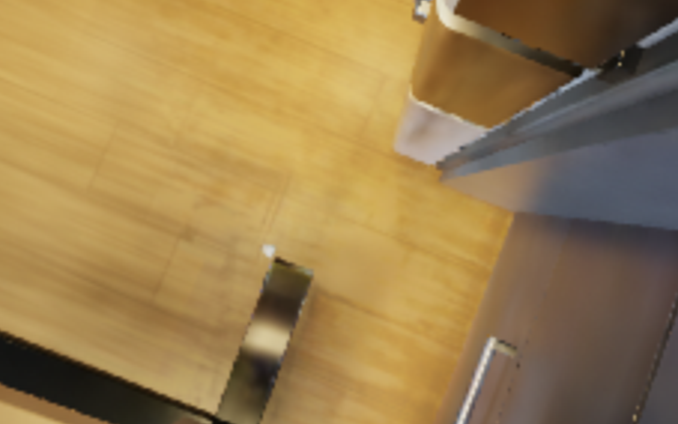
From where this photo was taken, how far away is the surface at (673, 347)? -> 42.5cm.
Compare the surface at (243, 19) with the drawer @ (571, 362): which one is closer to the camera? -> The drawer @ (571, 362).
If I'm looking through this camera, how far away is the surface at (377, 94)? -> 113.6cm.
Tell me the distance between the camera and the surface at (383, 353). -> 115.1cm.
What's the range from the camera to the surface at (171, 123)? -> 116.4cm.
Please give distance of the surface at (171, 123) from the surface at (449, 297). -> 59.8cm.
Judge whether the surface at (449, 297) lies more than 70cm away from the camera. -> Yes.
